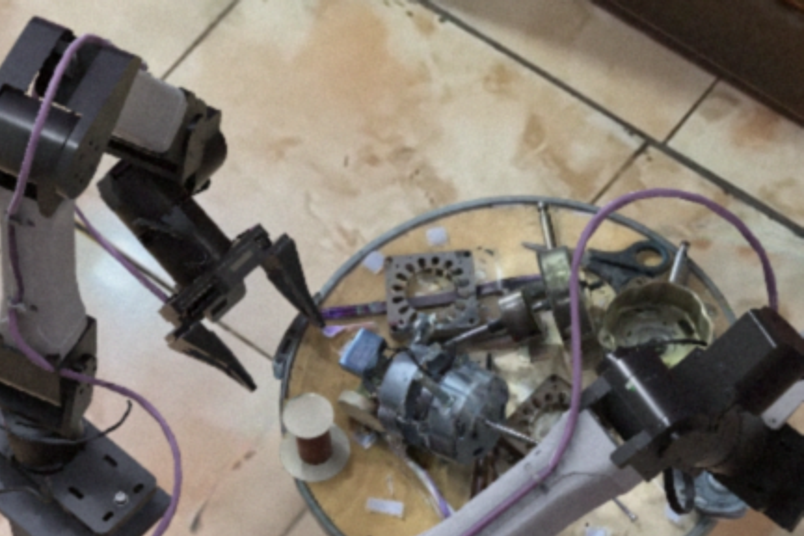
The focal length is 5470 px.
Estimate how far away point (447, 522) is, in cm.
391.8
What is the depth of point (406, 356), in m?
4.463
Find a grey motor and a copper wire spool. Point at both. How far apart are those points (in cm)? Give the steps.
Grey motor: pixel (451, 414), depth ≈ 442.1 cm
Copper wire spool: pixel (313, 443), depth ≈ 447.9 cm
Offset across the image ≈ 11.2 cm
Depth offset = 447.9 − 442.1 = 5.8 cm
Distance = √(offset across the image² + depth offset²) = √(11.2² + 5.8²) = 12.6 cm
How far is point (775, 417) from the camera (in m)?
4.030
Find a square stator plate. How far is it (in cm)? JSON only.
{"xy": [399, 328], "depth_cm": 454.4}
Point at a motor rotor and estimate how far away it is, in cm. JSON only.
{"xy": [518, 317], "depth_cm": 451.0}
